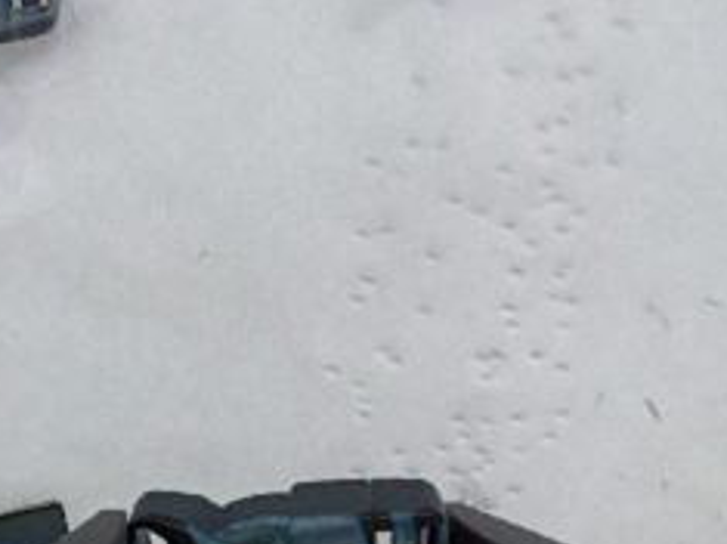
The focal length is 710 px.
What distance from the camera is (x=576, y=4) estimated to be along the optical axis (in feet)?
0.593

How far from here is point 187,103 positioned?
0.531 ft

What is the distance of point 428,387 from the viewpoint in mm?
174

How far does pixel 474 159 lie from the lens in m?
0.176

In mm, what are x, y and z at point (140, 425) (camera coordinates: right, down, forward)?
(-53, 36, 159)

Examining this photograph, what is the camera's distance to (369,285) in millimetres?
171

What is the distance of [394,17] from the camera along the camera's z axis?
0.172 m

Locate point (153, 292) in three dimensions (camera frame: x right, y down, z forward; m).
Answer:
(-0.050, 0.005, 0.160)

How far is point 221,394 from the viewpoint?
0.163m

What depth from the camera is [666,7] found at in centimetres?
18.5

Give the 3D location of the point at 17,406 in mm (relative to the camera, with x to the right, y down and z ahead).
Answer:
(-82, 31, 152)

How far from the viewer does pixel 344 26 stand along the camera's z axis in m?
0.170
